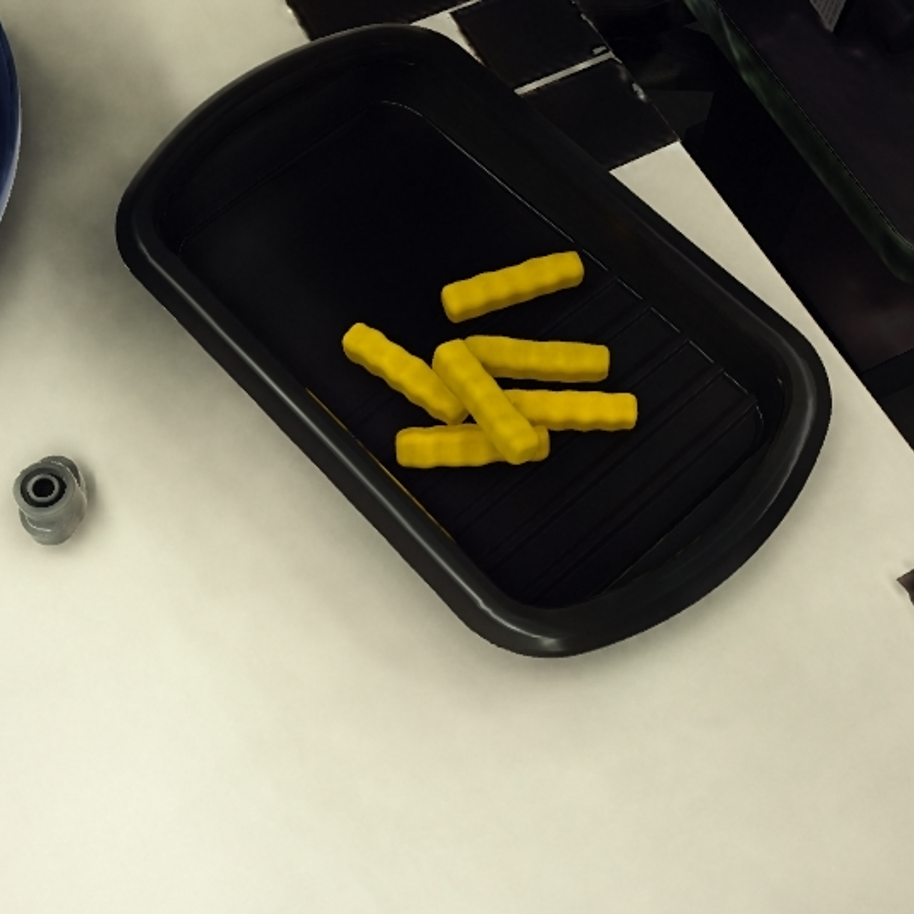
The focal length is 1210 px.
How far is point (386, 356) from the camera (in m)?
0.42
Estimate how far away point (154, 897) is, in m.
0.37
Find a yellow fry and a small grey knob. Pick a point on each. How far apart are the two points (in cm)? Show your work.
Yellow fry: pixel (535, 363), depth ~ 42.3 cm
Small grey knob: pixel (40, 498), depth ~ 40.1 cm
Gap in the image plane ~ 17.2 cm
Depth gap = 42.3 - 40.1 = 2.2 cm
Straight-line distance = sqrt(gap in the image plane**2 + depth gap**2) = sqrt(17.2**2 + 2.2**2) = 17.3 cm
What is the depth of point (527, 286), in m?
0.43
